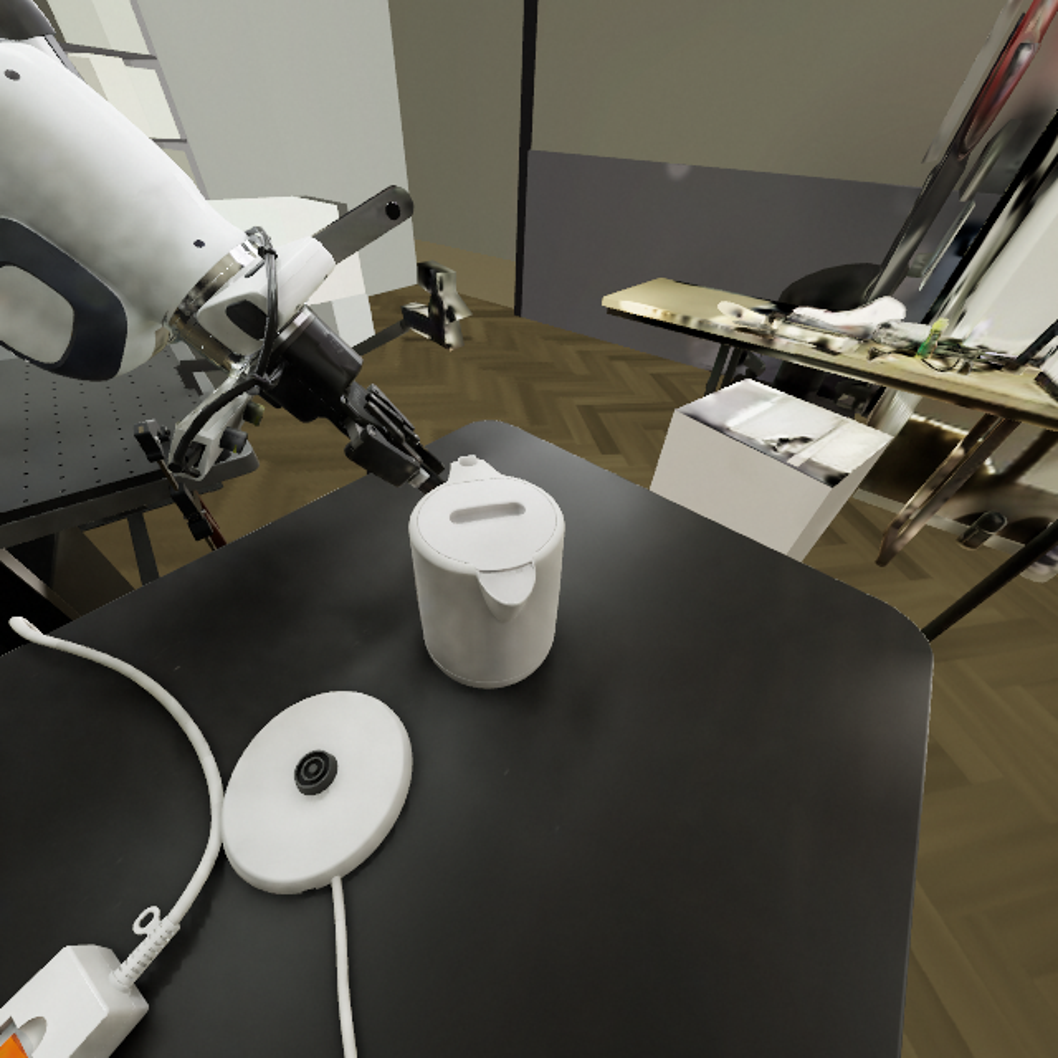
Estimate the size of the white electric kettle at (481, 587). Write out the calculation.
True span ≈ 19.8 cm
Endpoints: (473, 687), (491, 468)
Span in pixels = √((491 - 473)² + (687 - 468)²) = 220 px
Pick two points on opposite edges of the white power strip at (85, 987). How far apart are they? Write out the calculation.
True span ≈ 6.0 cm
Endpoints: (55, 955), (129, 1032)
Span in pixels = √((129 - 55)² + (1032 - 955)²) = 107 px
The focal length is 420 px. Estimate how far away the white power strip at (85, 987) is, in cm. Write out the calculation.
Depth = focal length × true span / span in pixels = 420 × 6.0 / 107 = 23.6 cm
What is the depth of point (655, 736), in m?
0.370
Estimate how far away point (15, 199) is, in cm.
22.9
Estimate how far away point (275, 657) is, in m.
0.403
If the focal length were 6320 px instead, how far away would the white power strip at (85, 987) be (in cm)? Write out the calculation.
Depth = focal length × true span / span in pixels = 6320 × 6.0 / 107 = 354.4 cm
